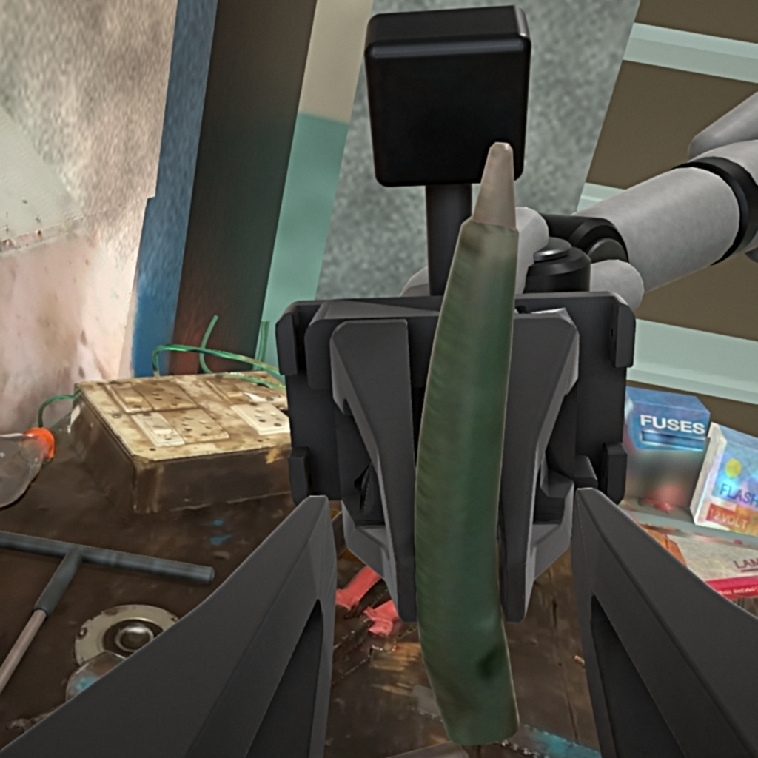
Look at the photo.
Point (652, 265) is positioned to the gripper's right.
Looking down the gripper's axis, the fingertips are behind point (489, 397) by 1.0 in.
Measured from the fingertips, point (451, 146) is 5.0 in away.
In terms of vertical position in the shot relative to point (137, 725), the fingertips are further up.
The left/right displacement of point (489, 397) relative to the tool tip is 0.3 in right.
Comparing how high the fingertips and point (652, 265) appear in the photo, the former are lower.
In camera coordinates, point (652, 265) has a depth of 15.6 in.
